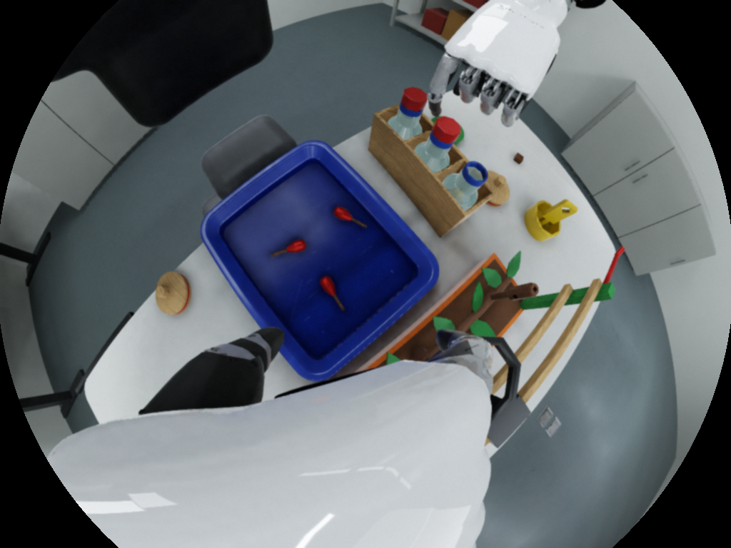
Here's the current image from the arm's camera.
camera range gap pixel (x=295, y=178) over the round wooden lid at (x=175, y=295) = 6.5 centimeters
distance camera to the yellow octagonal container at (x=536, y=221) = 34.6 centimeters
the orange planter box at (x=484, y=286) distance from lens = 30.2 centimeters
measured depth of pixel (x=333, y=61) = 131.9 centimeters
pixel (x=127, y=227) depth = 100.1 centimeters
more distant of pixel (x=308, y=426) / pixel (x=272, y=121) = Pixel (x=272, y=121)
